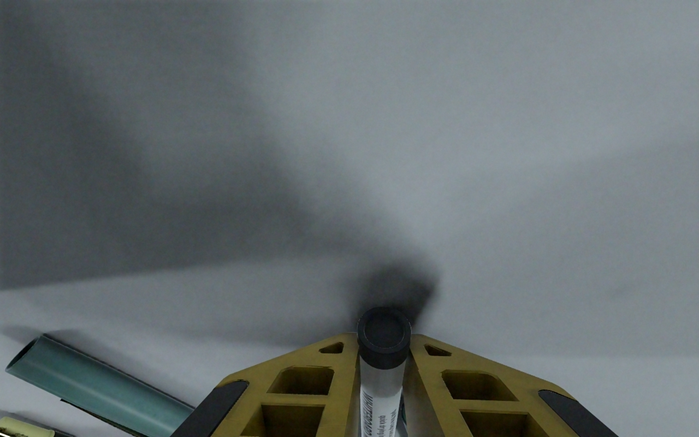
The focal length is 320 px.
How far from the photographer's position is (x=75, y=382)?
3.79 inches

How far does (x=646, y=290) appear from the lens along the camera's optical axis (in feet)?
0.241

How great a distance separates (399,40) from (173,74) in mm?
34

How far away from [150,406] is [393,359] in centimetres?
9.2

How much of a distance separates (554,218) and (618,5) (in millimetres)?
35

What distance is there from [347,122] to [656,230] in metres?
0.064

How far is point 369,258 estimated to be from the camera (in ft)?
0.234

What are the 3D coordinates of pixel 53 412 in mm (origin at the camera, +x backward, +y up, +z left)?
(-134, -81, 124)

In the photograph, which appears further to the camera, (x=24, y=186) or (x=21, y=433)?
(x=21, y=433)

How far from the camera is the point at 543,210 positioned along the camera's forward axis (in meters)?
0.061

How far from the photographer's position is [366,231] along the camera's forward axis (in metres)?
0.067

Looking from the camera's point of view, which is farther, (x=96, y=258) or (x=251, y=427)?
(x=96, y=258)

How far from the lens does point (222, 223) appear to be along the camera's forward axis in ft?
0.220

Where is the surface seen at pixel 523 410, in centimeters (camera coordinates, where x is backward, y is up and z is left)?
(-5.2, -3.1, -2.8)

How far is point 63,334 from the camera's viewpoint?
0.317 ft

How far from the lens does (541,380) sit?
6.1 centimetres
